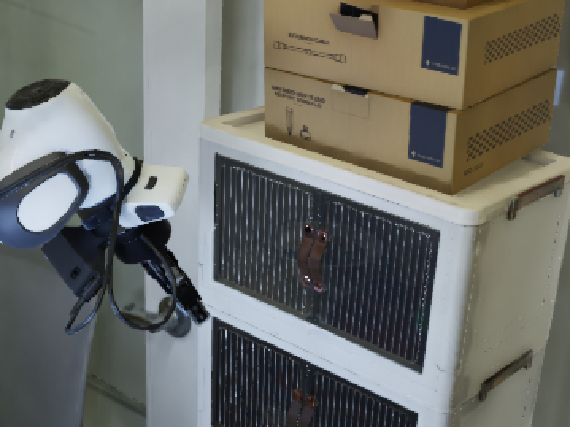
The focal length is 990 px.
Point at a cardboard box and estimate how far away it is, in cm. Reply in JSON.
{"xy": [369, 53], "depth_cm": 125.3}
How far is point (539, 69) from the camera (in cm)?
134.6
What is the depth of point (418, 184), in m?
1.272
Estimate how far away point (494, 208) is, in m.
1.212
